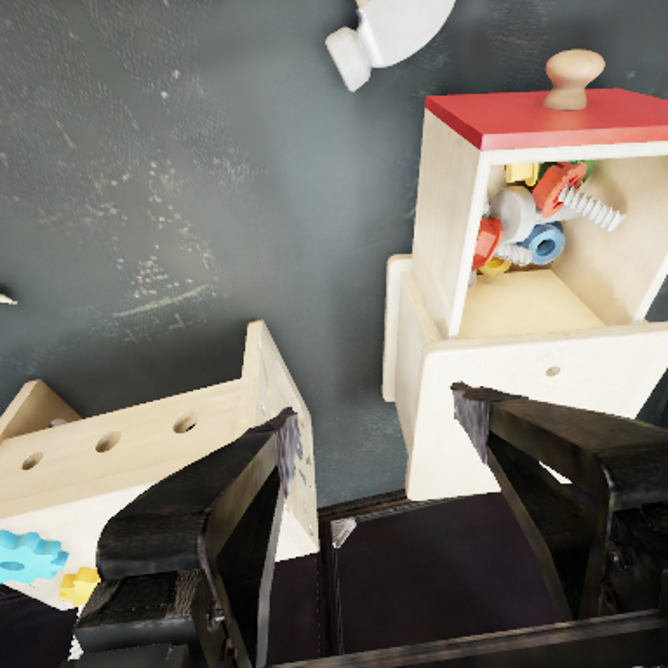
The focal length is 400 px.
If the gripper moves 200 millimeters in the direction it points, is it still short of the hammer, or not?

Nope.

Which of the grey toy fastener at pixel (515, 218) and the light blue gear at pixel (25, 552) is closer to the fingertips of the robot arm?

grey toy fastener

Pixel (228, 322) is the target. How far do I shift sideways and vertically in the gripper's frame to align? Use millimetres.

left: 98 / down: 38

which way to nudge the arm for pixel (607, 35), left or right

right

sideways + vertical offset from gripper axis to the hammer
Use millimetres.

right: 14 / up: 134

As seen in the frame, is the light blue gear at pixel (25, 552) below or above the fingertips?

Below.

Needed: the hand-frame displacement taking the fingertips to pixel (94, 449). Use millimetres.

left: 170 / down: 87 / forward: 81

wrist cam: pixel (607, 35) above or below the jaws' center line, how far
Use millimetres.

up: 144

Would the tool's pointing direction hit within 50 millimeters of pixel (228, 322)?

Nope.

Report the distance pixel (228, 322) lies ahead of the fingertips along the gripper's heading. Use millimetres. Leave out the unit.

167

